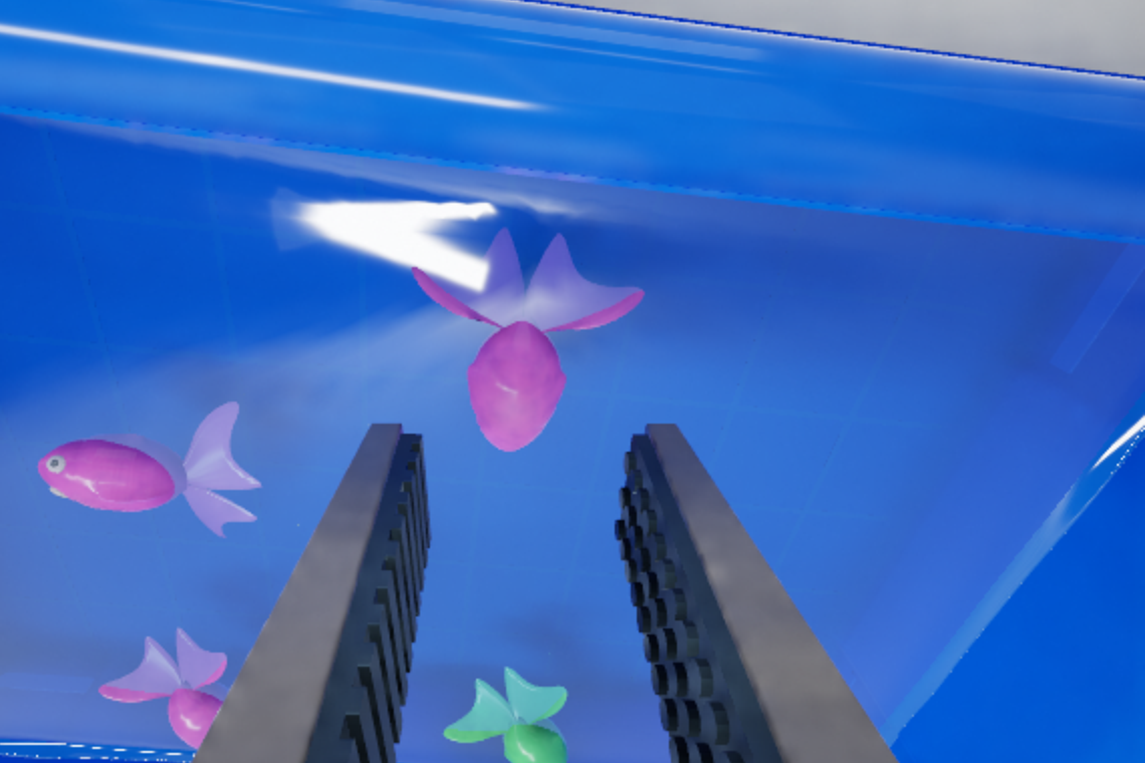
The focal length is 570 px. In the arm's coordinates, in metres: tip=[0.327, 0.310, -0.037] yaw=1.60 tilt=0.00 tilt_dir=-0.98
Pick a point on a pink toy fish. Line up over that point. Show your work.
Pink toy fish: at (505, 378)
Going straight down, the gripper lands at: (519, 419)
Gap right in the image: about -0.003 m
Gap up in the image: about 0.008 m
Image right, in the arm's axes = (cos(yaw), sin(yaw)) = (cos(1.60), sin(1.60)) = (-0.029, 1.000)
Image up, in the arm's axes = (-sin(yaw), cos(yaw)) = (-1.000, -0.029)
Move = gap right * image right + gap up * image up = -0.003 * (-0.029, 1.000) + 0.008 * (-1.000, -0.029) = (-0.008, -0.003) m
Goal = tip + move = (0.327, 0.310) + (-0.008, -0.003) = (0.319, 0.307) m
Length of the move = sqrt((-0.008)^2 + (-0.003)^2) = 0.009 m
Lined up to begin with (within 0.02 m)? 0.009 < 0.02, so yes
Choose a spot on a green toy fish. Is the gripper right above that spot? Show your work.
Green toy fish: at (531, 757)
Going straight down, the gripper lands at: (519, 419)
Gap right in the image: about 0.005 m
Gap up in the image: about -0.109 m
Image right, in the arm's axes = (cos(yaw), sin(yaw)) = (cos(1.60), sin(1.60)) = (-0.029, 1.000)
Image up, in the arm's axes = (-sin(yaw), cos(yaw)) = (-1.000, -0.029)
Move = gap right * image right + gap up * image up = 0.005 * (-0.029, 1.000) + (-0.109) * (-1.000, -0.029) = (0.109, 0.008) m
Goal = tip + move = (0.327, 0.310) + (0.109, 0.008) = (0.436, 0.318) m
Length of the move = sqrt(0.109^2 + 0.008^2) = 0.109 m
Lined up (within 0.02 m)? 0.109 >= 0.02, so no
